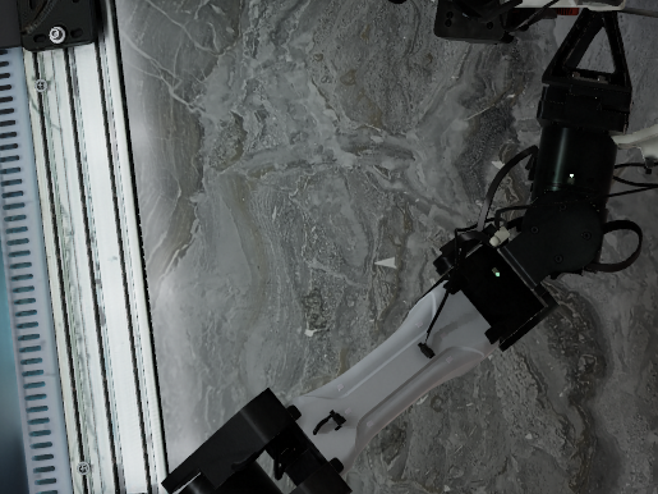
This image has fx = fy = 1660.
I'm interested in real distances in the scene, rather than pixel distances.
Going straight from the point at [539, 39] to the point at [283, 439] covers 0.5 m.
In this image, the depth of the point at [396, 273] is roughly 1.5 m.
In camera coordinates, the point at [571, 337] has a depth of 1.5 m.
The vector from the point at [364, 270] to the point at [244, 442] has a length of 0.4 m.
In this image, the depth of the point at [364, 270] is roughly 1.5 m.
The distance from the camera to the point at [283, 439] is 1.1 m.
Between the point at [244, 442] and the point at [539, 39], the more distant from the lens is the point at [539, 39].
